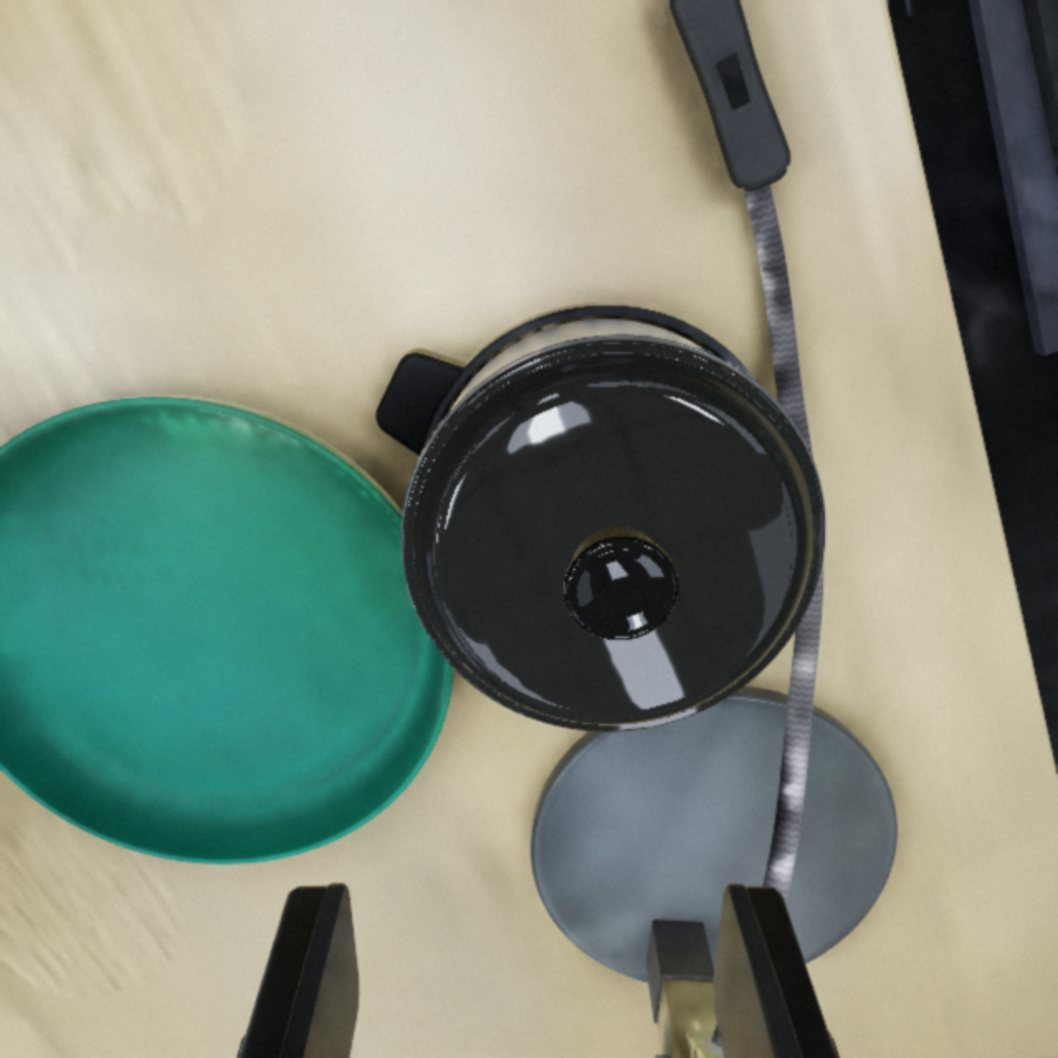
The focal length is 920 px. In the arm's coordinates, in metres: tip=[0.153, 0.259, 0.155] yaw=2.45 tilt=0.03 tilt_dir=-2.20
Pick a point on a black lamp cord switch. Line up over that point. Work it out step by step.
Black lamp cord switch: pixel (734, 138)
Going straight down, the gripper lands at: (532, 546)
Gap right in the image ≈ 0.059 m
Gap up in the image ≈ 0.105 m
Image right, in the arm's axes = (cos(yaw), sin(yaw)) = (cos(2.45), sin(2.45)) = (-0.770, 0.638)
Image up, in the arm's axes = (-sin(yaw), cos(yaw)) = (-0.638, -0.770)
Move = gap right · image right + gap up · image up = 0.059 · (-0.770, 0.638) + 0.105 · (-0.638, -0.770) = (-0.112, -0.043) m
New position = tip + move = (0.153, 0.259) + (-0.112, -0.043) = (0.041, 0.216) m
Distance to move = √((-0.112)² + (-0.043)²) = 0.120 m
Lined up before moving (within 0.02 m)? 0.120 ≥ 0.02, so no
